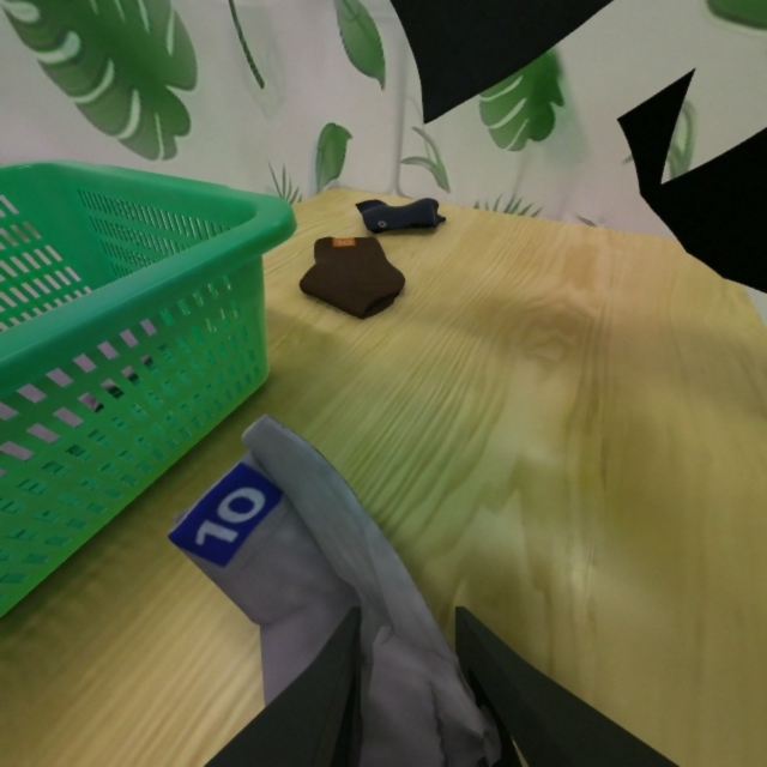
the green plastic basket at (65, 217) distance from fingertips = 14.7 inches.
end effector advance needed to reach the brown sock at (360, 265) = 8.8 inches.
end effector to the navy sock at (386, 219) axial = 11.9 inches.
wrist-cam end effector alignment to the brown sock at (360, 265) = Left 1.3 inches, then up 8.0 inches.
pre-approach end effector alignment for the navy sock at (386, 219) = Left 0.2 inches, then up 11.6 inches.
